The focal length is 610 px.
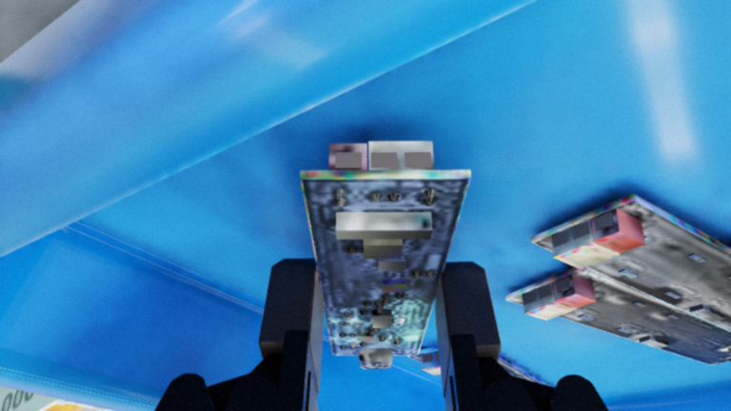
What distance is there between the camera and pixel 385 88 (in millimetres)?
85

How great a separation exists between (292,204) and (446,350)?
38 millimetres

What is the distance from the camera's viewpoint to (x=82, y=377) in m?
0.12

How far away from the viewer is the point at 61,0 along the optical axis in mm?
93

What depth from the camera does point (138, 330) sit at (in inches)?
5.12

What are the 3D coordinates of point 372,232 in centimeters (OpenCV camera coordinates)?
(0.1, 0.4, 8.8)

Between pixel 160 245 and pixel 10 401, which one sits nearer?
pixel 160 245

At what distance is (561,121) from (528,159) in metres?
0.01

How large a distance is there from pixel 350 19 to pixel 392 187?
0.05m

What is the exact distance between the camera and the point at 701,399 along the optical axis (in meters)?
0.22

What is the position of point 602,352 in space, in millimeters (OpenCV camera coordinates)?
(73, 45, 187)

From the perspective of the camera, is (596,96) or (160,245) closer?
(596,96)

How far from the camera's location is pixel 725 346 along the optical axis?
175mm

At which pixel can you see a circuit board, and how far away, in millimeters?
(374,222), 88 millimeters

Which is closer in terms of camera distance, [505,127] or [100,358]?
[505,127]

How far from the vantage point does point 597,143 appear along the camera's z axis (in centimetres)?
9.6

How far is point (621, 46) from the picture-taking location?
78 mm

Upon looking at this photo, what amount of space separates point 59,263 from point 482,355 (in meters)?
0.08
